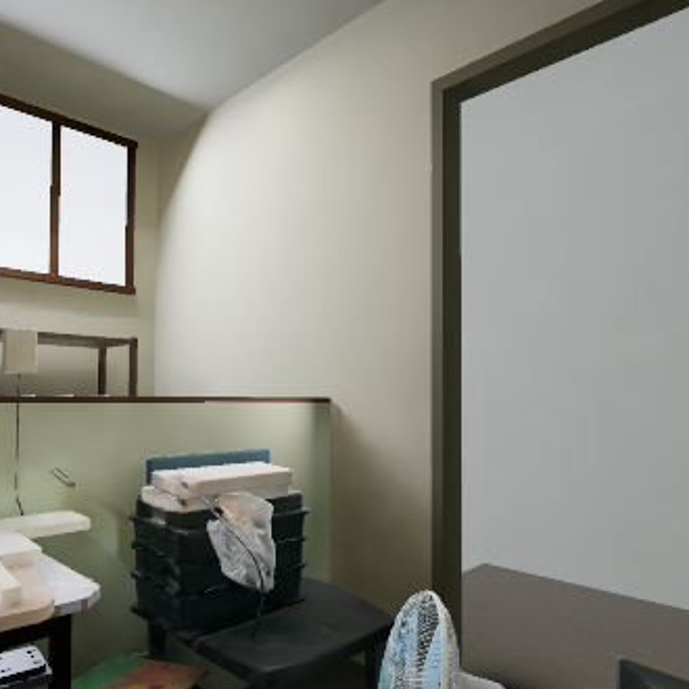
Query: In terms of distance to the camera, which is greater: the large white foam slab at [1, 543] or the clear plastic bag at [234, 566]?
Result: The clear plastic bag is farther.
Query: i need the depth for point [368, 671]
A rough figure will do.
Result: I'd say 1.4 metres.
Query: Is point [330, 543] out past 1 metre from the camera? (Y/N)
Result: Y
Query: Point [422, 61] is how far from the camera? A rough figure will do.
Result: Point [422, 61] sits about 2.1 metres away.
